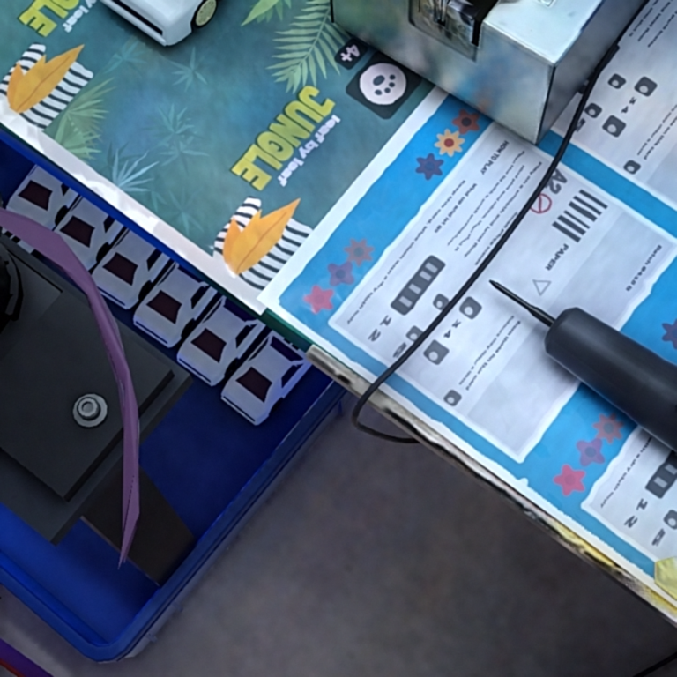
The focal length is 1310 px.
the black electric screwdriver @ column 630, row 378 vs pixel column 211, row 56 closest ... the black electric screwdriver @ column 630, row 378
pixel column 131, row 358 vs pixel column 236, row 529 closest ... pixel column 131, row 358
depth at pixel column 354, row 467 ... 133 centimetres
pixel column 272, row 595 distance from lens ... 129 centimetres
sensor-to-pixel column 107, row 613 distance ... 129 centimetres
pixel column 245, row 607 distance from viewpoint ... 129 centimetres
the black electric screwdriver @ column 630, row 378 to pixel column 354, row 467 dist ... 78 centimetres
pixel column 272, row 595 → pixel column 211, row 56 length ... 75 centimetres
